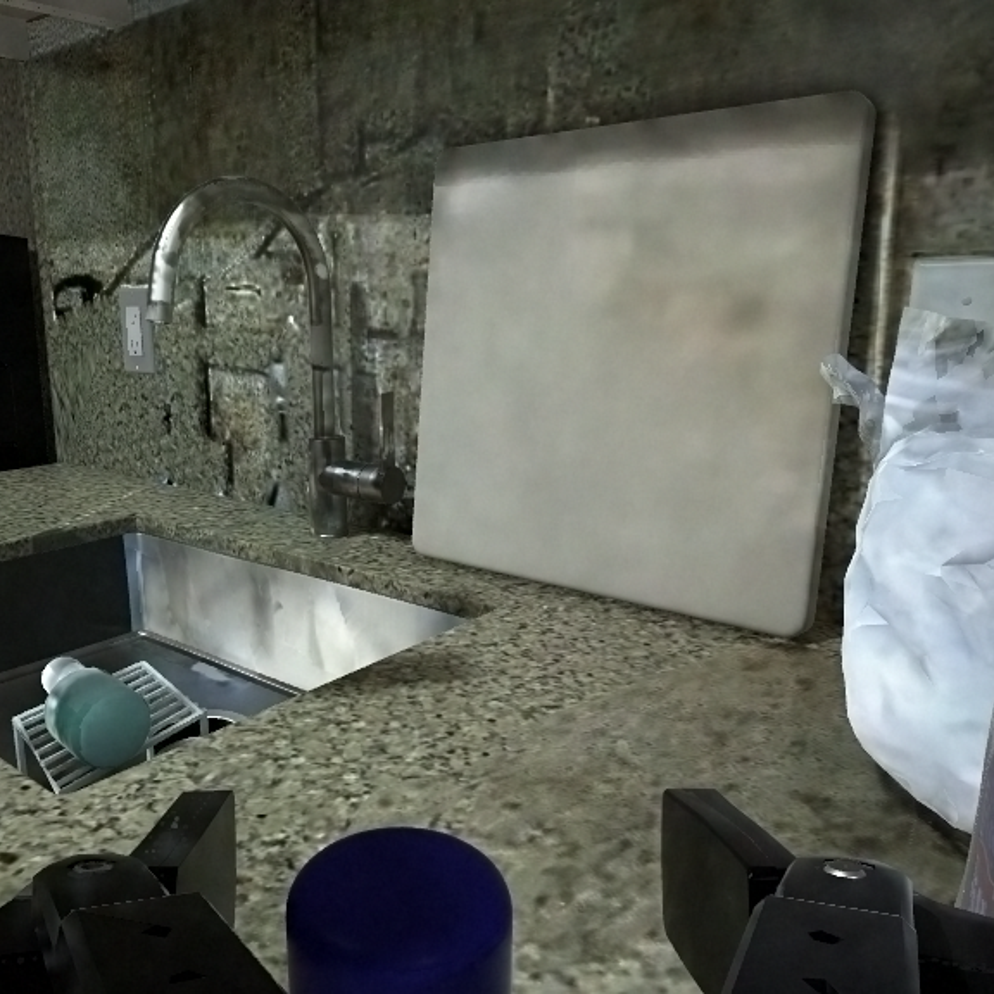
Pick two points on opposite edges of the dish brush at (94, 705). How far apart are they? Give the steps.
True span ≈ 5.1 cm
Edge pixels: (66, 748), (114, 676)
Span in pixels = √((114 - 66)² + (748 - 676)²) = 87 px
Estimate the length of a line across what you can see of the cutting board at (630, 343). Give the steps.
True span ≈ 37.9 cm
Edge pixels: (600, 595), (658, 117)
Span in pixels = √((658 - 600)² + (595 - 117)²) = 482 px
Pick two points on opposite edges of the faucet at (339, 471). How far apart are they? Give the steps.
True span ≈ 10.9 cm
Edge pixels: (339, 434), (339, 537)
Span in pixels = 537 - 434 = 103 px
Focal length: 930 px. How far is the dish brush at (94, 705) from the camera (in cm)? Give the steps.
Distance from the camera = focal length · true span / span in pixels = 930 · 5.1 / 87 = 54.5 cm
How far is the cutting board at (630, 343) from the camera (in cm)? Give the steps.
Distance from the camera = focal length · true span / span in pixels = 930 · 37.9 / 482 = 73.1 cm
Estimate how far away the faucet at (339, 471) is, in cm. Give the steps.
Distance from the camera = focal length · true span / span in pixels = 930 · 10.9 / 103 = 98.4 cm
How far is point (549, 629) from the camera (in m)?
0.711
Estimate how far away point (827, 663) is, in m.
0.638
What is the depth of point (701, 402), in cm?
70.5
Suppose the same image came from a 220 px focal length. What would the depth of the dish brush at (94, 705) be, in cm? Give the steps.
Distance from the camera = focal length · true span / span in pixels = 220 · 5.1 / 87 = 12.9 cm
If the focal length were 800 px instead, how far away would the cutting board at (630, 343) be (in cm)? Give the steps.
Distance from the camera = focal length · true span / span in pixels = 800 · 37.9 / 482 = 62.9 cm
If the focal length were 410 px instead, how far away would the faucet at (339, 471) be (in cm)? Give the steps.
Distance from the camera = focal length · true span / span in pixels = 410 · 10.9 / 103 = 43.4 cm
